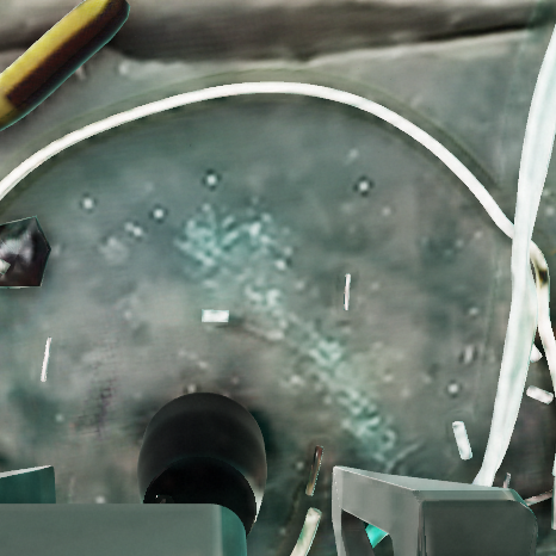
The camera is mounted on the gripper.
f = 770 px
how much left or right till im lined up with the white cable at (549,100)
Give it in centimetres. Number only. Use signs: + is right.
+10.0
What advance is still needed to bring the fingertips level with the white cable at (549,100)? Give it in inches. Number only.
1.2
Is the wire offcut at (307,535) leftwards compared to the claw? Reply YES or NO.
NO
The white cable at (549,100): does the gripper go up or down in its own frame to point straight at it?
up
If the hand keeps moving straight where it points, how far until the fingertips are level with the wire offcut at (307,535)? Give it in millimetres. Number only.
39
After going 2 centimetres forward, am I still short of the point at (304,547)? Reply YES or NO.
YES
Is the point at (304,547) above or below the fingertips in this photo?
below
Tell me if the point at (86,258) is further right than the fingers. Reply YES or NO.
NO
